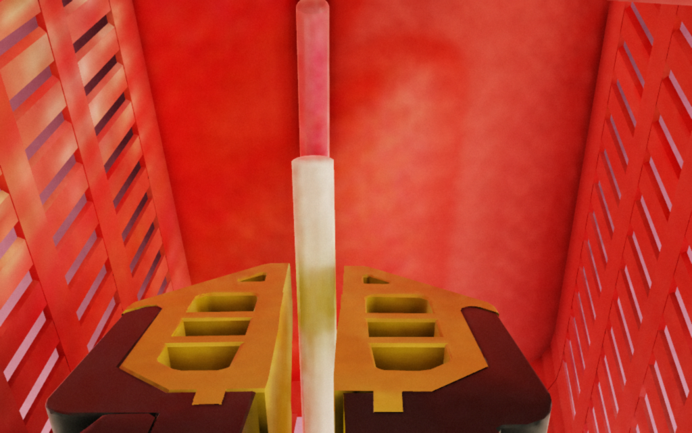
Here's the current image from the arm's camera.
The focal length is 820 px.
| the pink tube seen at (310,45) camera range | 17.4 cm. |
| farther from viewpoint the white stick seen at (321,372) vs pixel (444,187) | Pixel (444,187). |
| measured depth of pixel (558,90) | 19.3 cm. |
| distance from camera to pixel (378,249) | 22.2 cm. |
